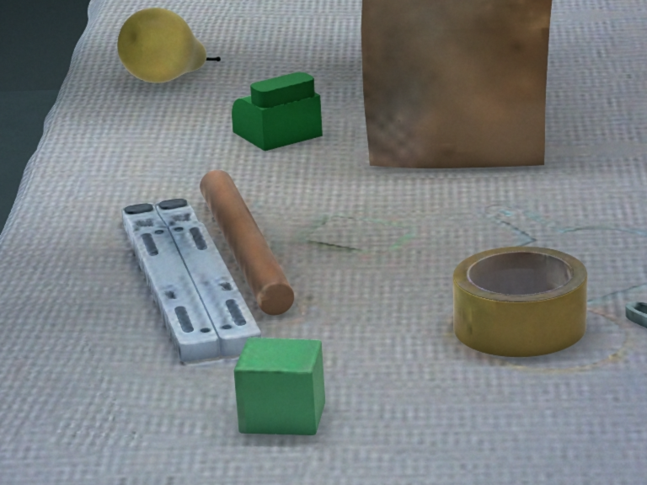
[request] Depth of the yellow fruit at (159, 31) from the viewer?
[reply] About 2.16 metres
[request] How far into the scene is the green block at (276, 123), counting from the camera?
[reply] About 2.02 metres
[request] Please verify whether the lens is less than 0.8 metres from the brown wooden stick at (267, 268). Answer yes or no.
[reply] No
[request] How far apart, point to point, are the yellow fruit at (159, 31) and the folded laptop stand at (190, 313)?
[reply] About 0.55 metres
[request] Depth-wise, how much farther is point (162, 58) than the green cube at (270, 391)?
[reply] About 0.65 metres
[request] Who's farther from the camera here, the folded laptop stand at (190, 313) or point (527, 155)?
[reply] Point (527, 155)
